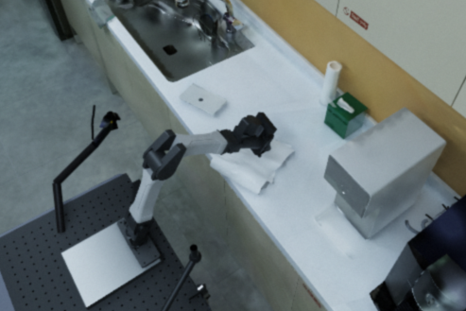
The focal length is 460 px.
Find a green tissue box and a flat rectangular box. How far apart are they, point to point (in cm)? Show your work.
Green tissue box: pixel (348, 121), depth ~ 176.8 cm
Flat rectangular box: pixel (206, 101), depth ~ 191.6 cm
Gap across the image ~ 57.8 cm
Depth gap = 191.6 - 176.8 = 14.8 cm
Straight-line distance = sqrt(gap across the image**2 + depth gap**2) = sqrt(57.8**2 + 14.8**2) = 59.7 cm
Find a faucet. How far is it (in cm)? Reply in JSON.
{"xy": [182, 1], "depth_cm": 203.3}
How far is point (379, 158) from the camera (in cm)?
131.8
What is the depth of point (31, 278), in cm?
149.5
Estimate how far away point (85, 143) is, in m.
2.807
